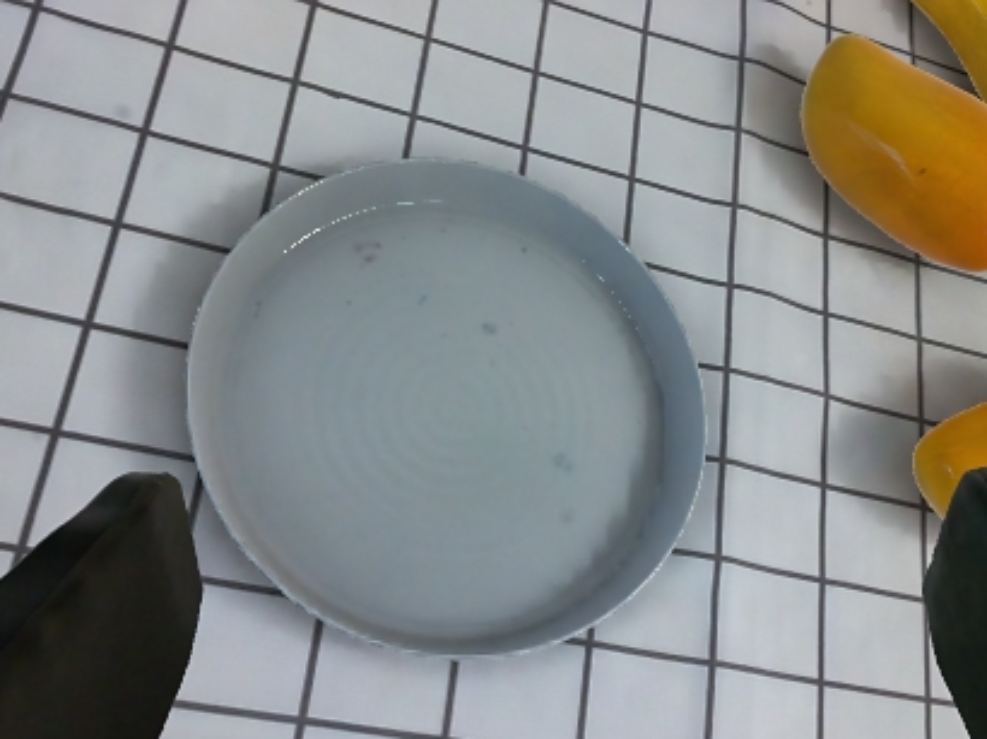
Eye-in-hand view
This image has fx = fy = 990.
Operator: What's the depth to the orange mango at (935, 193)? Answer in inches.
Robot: The range from the camera to the orange mango at (935, 193) is 16.1 inches.
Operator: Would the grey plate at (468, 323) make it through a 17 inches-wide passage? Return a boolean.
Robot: true
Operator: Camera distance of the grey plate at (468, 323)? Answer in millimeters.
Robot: From the lens, the grey plate at (468, 323) is about 373 millimeters away.
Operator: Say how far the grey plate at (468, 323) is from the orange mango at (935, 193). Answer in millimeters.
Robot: The vector from the grey plate at (468, 323) to the orange mango at (935, 193) has a length of 203 millimeters.
